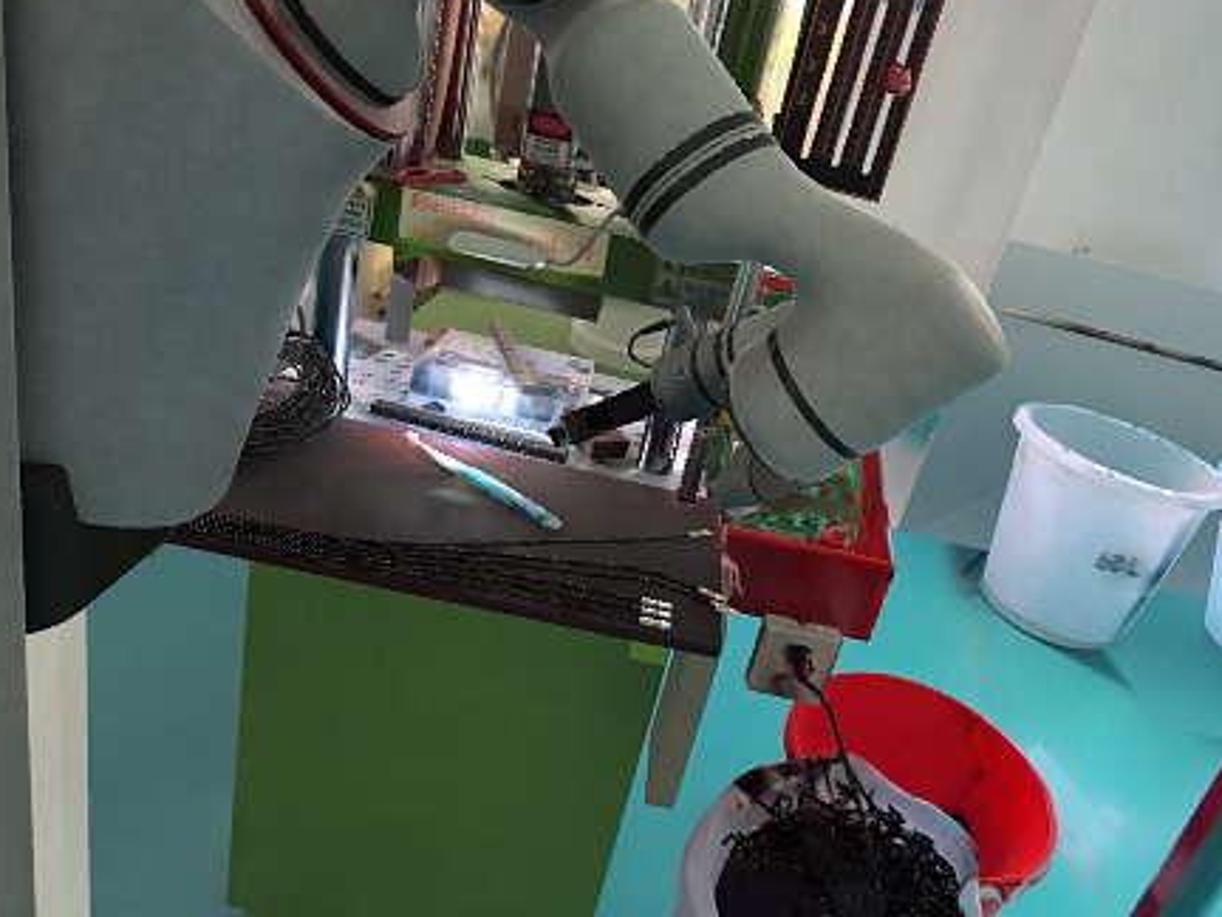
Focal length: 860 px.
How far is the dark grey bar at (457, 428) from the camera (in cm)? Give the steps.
True span ≈ 21.6 cm
Edges: (370, 405), (568, 457)
Apparent span = √((568 - 370)² + (457 - 405)²) = 205 px
Distance = focal length × true span / apparent span = 860 × 21.6 / 205 = 90.6 cm
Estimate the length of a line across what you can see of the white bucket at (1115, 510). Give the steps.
True span ≈ 68.1 cm
Edges: (1053, 633), (1135, 427)
Apparent span = √((1135 - 1053)² + (633 - 427)²) = 222 px
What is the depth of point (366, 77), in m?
0.380
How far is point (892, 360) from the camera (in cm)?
32.3
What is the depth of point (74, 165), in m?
0.330
